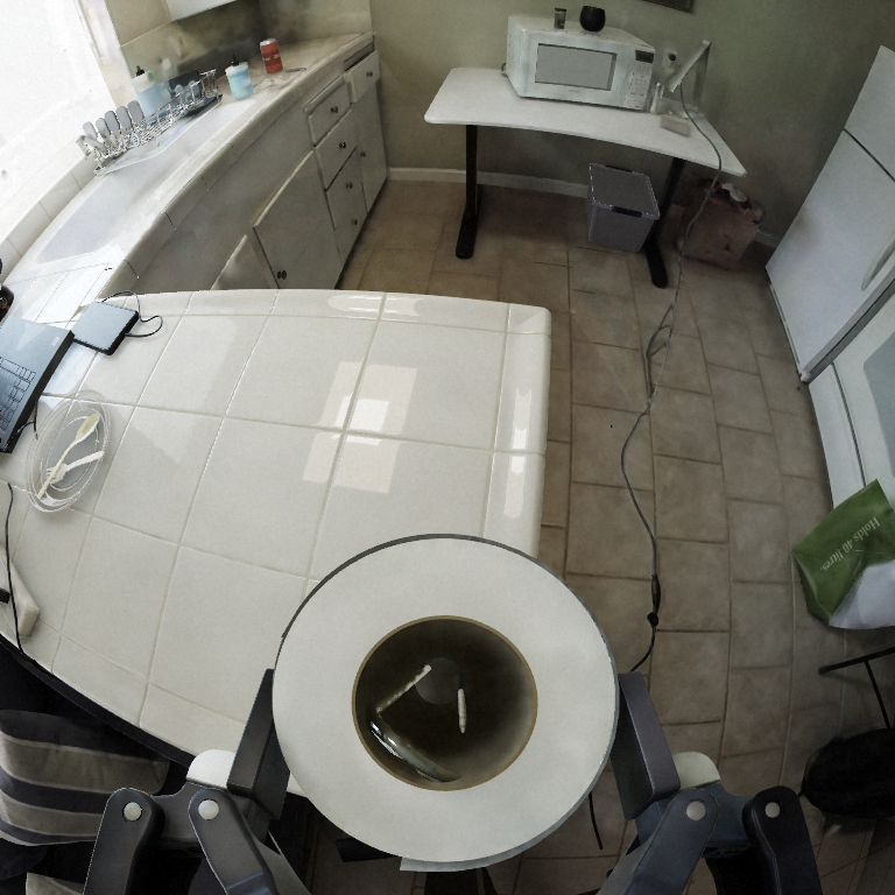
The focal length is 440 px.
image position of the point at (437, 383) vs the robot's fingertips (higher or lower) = higher
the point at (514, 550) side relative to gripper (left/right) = right
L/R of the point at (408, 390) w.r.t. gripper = left
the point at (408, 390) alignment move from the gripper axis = left by 0.043 metres, down by 0.038 metres
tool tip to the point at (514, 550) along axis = 0.009 metres
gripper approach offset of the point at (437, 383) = 0.376 metres
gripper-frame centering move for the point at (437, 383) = left by 0.012 metres, down by 0.032 metres
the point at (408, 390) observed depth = 0.466 metres
